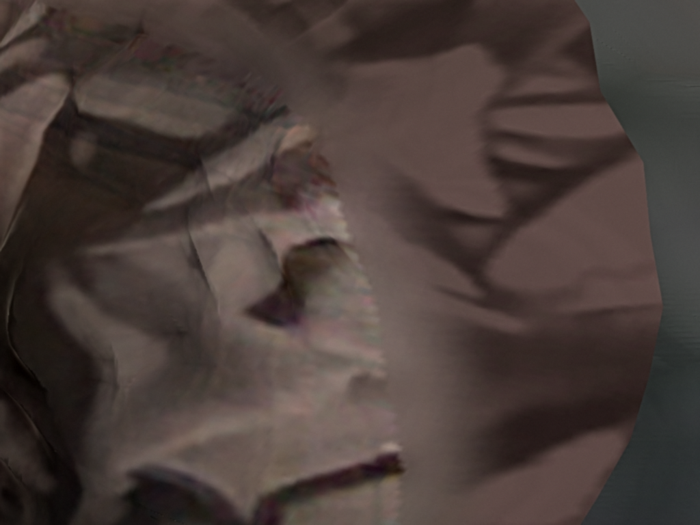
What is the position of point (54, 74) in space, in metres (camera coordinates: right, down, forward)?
(-0.087, -0.056, 0.505)

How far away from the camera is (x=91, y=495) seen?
0.438 m

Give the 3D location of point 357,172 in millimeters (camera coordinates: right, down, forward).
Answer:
(2, -25, 485)

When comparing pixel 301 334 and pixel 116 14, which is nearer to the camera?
pixel 301 334

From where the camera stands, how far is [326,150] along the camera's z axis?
48.0 centimetres

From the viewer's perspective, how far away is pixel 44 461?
17.53 inches

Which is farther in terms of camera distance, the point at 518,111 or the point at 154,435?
the point at 518,111

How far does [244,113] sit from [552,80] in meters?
0.115

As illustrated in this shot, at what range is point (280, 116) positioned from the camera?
0.488 m

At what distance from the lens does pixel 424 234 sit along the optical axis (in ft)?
1.630

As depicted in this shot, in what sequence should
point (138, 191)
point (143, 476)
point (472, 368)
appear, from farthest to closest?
1. point (472, 368)
2. point (138, 191)
3. point (143, 476)

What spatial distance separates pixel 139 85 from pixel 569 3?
0.168 m

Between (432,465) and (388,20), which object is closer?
(432,465)

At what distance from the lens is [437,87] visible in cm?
52.0

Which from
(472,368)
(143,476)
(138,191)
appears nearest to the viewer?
(143,476)

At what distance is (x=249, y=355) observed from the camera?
0.463 meters

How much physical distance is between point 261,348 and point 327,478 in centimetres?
4.0

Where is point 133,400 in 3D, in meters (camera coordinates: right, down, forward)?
(-0.056, 0.036, 0.444)

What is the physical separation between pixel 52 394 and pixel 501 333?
0.466 ft

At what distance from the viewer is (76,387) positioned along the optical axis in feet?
1.462

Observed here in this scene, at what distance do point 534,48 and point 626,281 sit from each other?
0.269 ft

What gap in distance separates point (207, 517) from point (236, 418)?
28mm

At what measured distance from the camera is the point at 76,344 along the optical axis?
44.7 cm
